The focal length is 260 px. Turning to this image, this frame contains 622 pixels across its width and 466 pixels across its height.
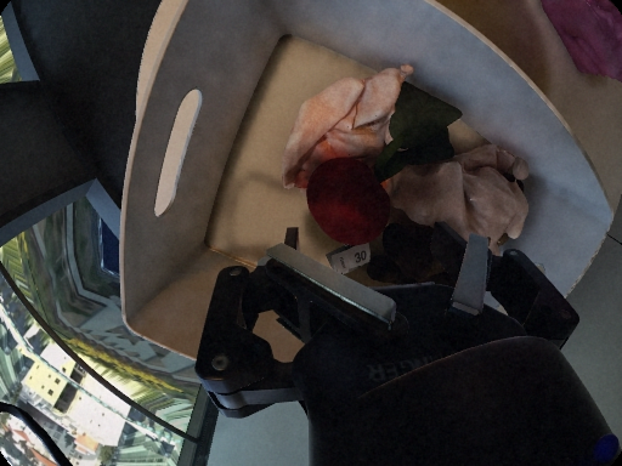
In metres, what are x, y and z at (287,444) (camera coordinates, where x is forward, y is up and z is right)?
(0.786, -0.827, -0.092)

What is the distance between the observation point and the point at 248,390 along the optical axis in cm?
6.5

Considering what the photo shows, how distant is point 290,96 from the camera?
0.243 m

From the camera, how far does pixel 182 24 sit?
9.2 centimetres

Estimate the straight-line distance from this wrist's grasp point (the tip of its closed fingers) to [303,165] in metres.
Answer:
0.103

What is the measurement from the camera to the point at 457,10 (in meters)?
0.192

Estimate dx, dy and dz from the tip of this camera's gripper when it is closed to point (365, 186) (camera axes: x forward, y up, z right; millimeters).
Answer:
(22, 33, 5)

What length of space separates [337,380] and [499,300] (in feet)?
0.345

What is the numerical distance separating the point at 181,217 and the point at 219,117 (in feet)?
0.319

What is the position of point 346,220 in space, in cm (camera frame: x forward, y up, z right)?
(19.3, 0.9, 2.7)

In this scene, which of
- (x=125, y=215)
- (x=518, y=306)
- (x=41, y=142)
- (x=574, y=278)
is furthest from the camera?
(x=41, y=142)

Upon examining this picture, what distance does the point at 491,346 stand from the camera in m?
0.037

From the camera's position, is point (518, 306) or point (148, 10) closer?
point (518, 306)

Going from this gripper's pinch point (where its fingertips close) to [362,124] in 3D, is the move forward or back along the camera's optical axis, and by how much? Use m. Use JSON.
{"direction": "forward", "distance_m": 0.044}

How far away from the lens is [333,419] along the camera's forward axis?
0.144 ft

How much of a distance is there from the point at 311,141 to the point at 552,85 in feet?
1.214

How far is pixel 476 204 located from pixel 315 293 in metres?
0.234

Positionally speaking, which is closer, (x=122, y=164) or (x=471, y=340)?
(x=471, y=340)

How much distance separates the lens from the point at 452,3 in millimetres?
188

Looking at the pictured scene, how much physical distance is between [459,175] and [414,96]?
9.4 cm

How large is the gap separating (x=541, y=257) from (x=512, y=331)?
237mm

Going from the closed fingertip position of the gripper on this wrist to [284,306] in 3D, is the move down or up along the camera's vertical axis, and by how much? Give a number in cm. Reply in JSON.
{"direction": "down", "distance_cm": 3.6}

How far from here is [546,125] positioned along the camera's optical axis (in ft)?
0.404

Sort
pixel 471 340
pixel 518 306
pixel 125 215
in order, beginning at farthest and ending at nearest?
pixel 125 215
pixel 518 306
pixel 471 340

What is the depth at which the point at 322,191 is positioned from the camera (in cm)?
19.6

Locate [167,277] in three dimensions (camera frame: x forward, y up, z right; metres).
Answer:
(0.234, -0.045, -0.145)

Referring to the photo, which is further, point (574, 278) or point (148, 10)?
point (148, 10)
